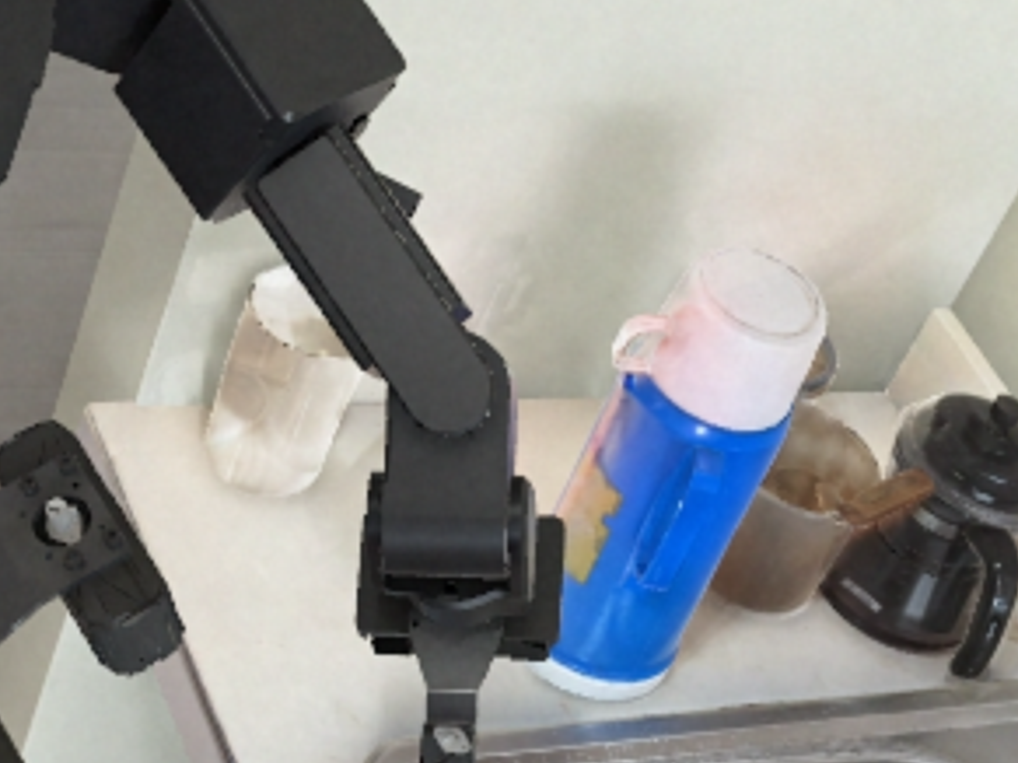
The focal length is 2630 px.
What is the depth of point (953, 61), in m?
1.740
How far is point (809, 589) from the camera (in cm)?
175.5
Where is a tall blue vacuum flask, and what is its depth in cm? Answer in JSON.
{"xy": [641, 530], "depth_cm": 155.7}
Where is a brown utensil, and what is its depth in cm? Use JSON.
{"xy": [872, 502], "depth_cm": 165.3}
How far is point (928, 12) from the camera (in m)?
1.696
